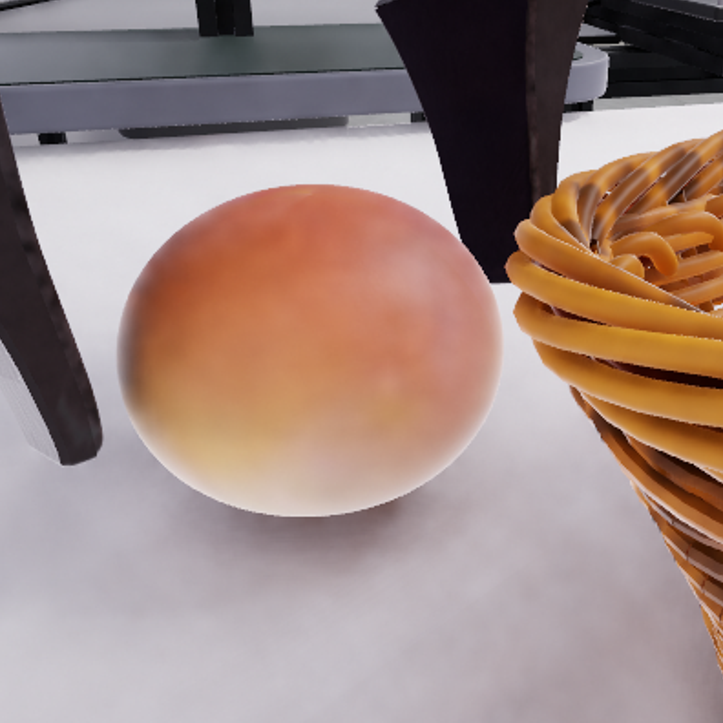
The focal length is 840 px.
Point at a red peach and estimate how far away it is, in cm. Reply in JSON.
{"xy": [289, 375], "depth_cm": 12.2}
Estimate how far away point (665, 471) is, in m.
0.07
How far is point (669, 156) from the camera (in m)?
0.11
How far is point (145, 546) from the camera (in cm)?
14.8
